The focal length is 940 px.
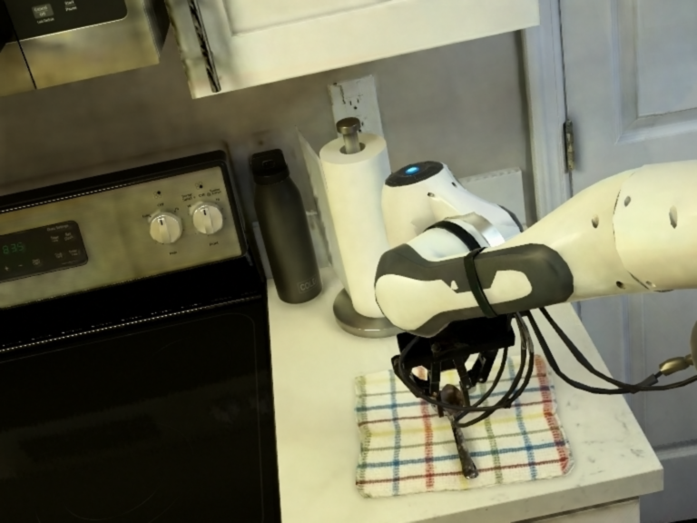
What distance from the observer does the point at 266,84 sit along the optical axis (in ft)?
5.06

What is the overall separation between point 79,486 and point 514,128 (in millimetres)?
918

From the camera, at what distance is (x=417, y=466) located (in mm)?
1241

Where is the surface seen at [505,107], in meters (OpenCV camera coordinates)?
(0.270, -0.264, 1.609)

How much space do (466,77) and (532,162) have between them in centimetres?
20.8

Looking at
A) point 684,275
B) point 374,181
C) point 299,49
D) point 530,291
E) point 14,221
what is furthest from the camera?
point 14,221

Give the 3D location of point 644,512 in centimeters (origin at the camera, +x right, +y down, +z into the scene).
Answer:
(68.1, 57.7, 215.4)

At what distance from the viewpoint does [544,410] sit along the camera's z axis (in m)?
1.28

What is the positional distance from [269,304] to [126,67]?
634 millimetres

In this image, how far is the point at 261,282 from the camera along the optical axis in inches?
66.97

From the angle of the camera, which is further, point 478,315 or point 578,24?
point 578,24

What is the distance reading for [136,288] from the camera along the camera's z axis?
1622mm

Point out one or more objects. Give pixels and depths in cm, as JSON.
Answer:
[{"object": "dark grey water bottle", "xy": [288, 220], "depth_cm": 153.0}, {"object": "spoon", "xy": [464, 451], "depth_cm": 122.9}]

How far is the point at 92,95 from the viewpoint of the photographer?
4.983ft

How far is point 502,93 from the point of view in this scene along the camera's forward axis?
1.59 meters

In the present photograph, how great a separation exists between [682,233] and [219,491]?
77.4cm

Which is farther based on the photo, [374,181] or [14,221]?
[14,221]

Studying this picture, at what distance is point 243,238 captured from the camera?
5.069 feet
